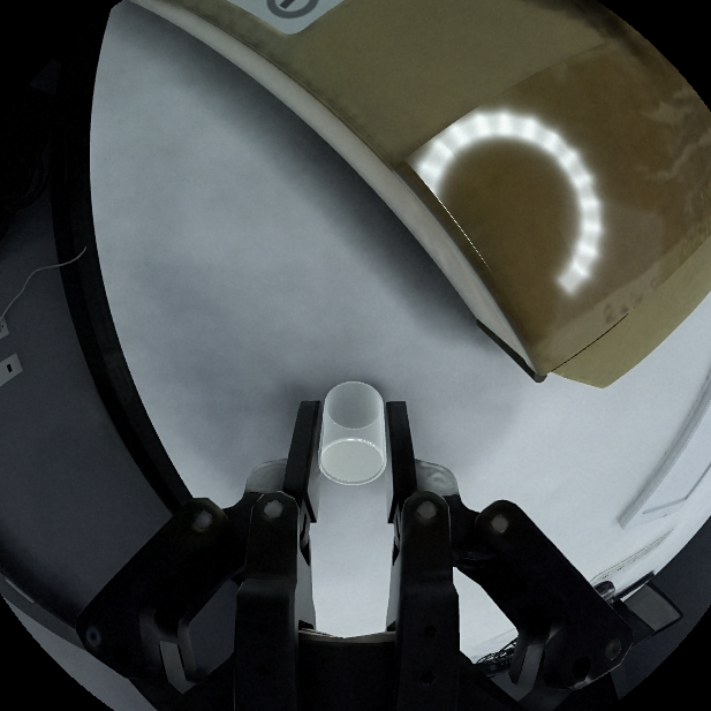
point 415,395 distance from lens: 12 cm.
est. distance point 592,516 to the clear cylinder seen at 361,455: 24 cm.
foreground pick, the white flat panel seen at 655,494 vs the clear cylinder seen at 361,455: The clear cylinder.
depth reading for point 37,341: 58 cm.
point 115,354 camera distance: 91 cm.
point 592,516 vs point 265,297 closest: Point 265,297.
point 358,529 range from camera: 16 cm.
